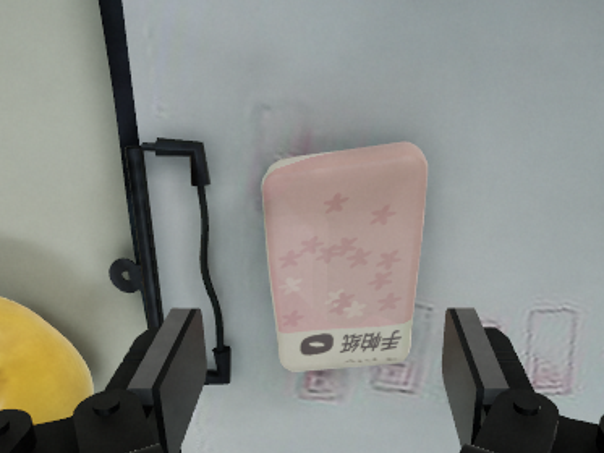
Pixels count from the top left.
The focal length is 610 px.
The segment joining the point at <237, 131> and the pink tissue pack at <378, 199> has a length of 5.7 centimetres.
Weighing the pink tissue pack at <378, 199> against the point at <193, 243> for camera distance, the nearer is the pink tissue pack at <378, 199>.
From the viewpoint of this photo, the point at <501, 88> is 20.8 centimetres away.
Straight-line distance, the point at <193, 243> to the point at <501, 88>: 12.2 centimetres.
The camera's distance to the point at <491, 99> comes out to 20.9 centimetres.
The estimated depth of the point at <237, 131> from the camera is 21.7 centimetres.
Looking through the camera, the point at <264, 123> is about 21.5 centimetres away.
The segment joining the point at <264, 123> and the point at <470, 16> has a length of 7.7 centimetres.
